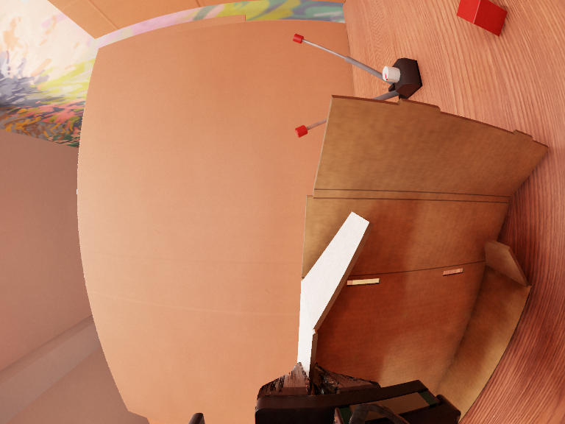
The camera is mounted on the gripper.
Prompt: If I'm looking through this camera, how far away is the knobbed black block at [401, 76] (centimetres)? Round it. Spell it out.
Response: Twenty-six centimetres

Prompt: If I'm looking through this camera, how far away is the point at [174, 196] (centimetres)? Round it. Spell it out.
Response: Fifty-eight centimetres

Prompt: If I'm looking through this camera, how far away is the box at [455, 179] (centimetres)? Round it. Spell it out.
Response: Twelve centimetres

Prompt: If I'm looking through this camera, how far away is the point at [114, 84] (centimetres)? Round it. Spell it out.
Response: Fifty-seven centimetres

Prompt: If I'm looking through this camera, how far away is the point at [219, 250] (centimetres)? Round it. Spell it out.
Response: Fifty-nine centimetres

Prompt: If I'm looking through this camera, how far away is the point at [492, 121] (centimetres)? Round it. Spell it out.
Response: Fifteen centimetres

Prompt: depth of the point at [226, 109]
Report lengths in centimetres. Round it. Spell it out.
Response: Fifty-seven centimetres

